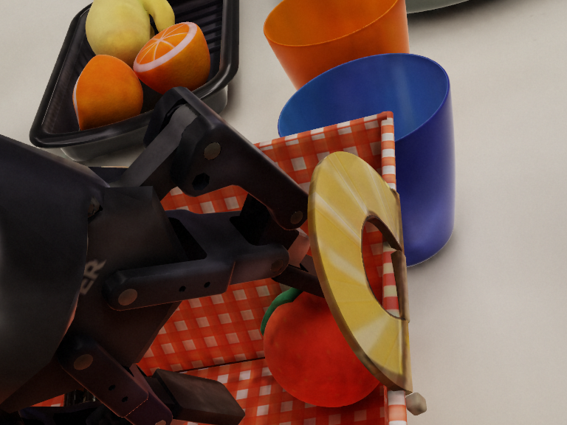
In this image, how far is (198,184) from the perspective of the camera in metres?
0.24

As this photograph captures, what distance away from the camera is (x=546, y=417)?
29.8 cm

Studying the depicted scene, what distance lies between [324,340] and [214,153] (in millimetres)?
104

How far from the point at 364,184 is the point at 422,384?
0.380 feet

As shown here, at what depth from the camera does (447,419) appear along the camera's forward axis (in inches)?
12.26

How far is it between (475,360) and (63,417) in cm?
16.3

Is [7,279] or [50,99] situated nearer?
[7,279]

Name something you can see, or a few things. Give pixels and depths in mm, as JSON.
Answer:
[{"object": "halved toy orange", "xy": [181, 66], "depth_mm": 554}]

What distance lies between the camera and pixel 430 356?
337mm

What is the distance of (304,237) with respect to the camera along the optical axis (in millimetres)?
282

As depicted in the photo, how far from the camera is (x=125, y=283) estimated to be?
23.3 cm

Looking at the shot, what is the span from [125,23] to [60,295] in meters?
0.43

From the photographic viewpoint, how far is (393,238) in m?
0.25

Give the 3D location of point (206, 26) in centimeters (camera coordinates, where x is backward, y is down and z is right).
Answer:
(-66.9, -15.2, -6.3)

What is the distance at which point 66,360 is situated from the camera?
238mm

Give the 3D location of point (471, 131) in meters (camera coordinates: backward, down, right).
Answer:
(-0.446, -0.045, 0.104)

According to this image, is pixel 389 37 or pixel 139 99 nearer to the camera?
pixel 389 37

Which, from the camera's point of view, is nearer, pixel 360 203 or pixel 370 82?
pixel 360 203
